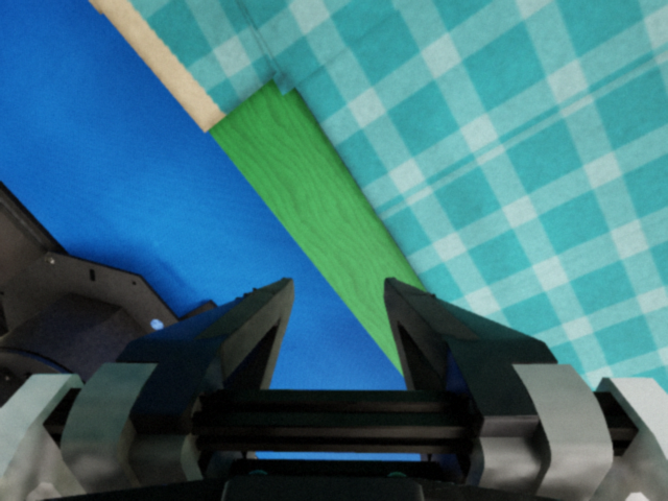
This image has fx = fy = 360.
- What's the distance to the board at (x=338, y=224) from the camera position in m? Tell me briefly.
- The board at (x=338, y=224) is at a depth of 0.209 m.
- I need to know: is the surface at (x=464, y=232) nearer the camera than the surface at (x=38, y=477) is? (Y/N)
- N
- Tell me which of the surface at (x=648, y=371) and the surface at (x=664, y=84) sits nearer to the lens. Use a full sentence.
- Between the surface at (x=664, y=84) and the surface at (x=648, y=371), the nearer to the camera turns out to be the surface at (x=664, y=84).
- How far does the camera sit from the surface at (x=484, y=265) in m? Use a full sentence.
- In this image, the depth of the surface at (x=484, y=265) is roughly 0.202 m.
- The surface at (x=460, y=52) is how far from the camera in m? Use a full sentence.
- Measured from the camera, the surface at (x=460, y=52) is 0.160 m away.
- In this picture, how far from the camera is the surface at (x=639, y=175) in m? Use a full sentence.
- The surface at (x=639, y=175) appears at a camera distance of 0.172 m.
